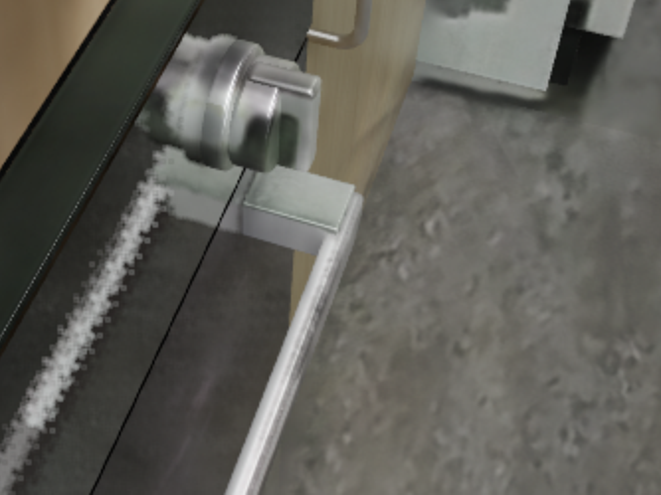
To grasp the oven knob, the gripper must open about 37 mm.
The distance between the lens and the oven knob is 397 mm.
